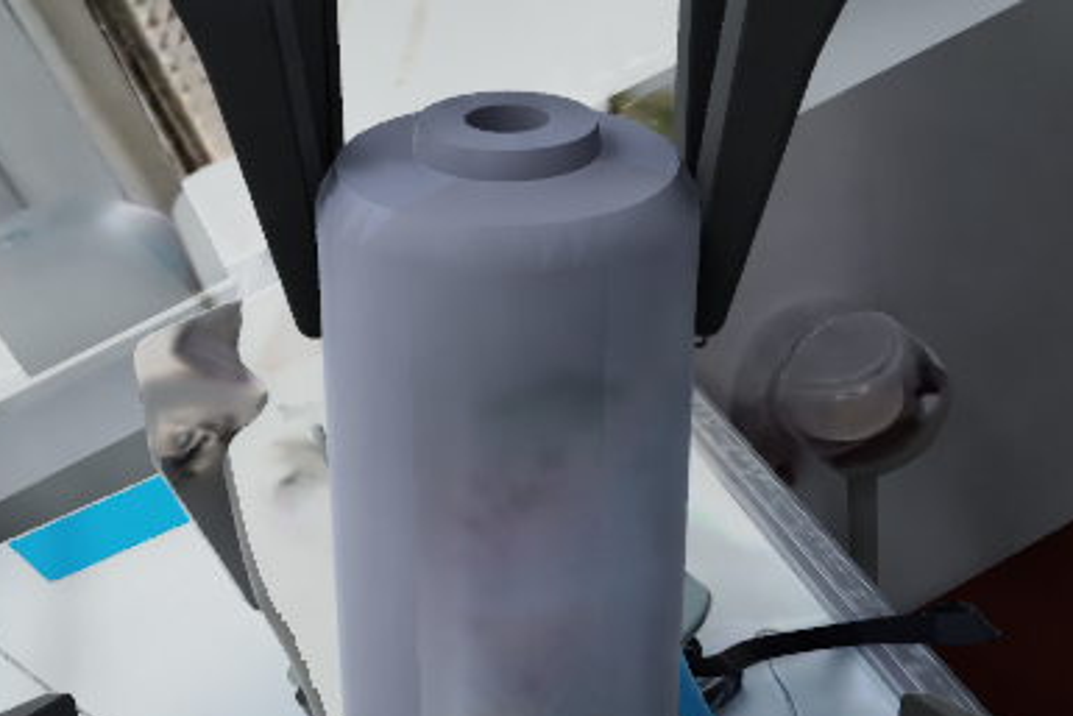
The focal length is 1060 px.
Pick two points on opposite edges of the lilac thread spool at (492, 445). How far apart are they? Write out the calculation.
Actual span ≈ 4.1 cm
Opposite edges: (326, 445), (690, 445)
Apparent span = 690 - 326 = 364 px
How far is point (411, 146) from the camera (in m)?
0.11
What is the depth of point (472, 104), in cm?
11.5
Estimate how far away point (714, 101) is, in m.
0.11
